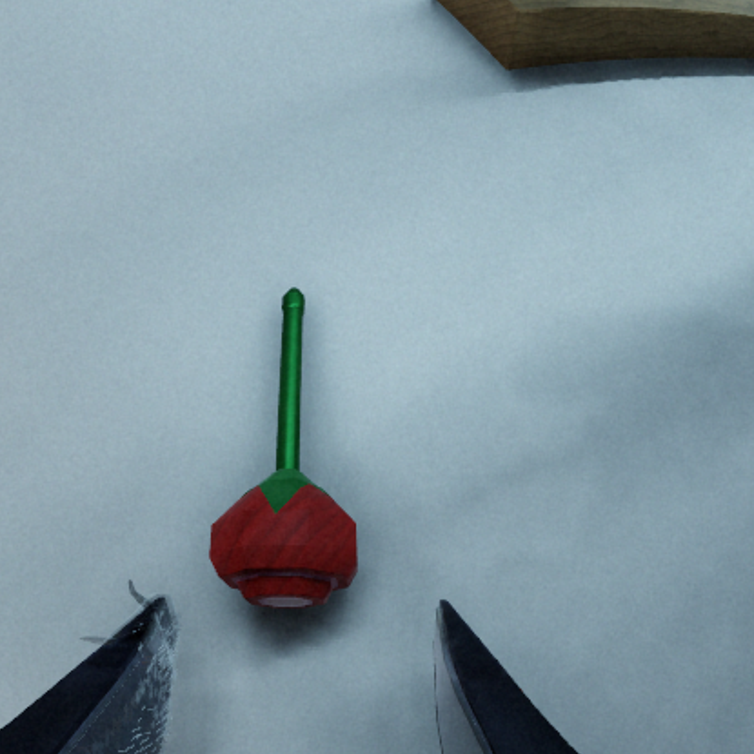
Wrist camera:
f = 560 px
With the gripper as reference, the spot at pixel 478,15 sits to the right.
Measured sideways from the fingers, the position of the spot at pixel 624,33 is 4.9 inches to the right.
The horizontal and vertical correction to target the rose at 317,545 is 0.1 inches to the right and 0.6 inches up.
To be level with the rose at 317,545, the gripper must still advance 0.3 inches.
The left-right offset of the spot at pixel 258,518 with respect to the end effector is 0.3 inches to the left.
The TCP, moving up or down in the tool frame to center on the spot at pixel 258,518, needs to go 0.7 inches up.
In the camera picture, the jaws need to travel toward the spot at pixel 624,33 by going up.
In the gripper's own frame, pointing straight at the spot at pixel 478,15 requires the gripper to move up.
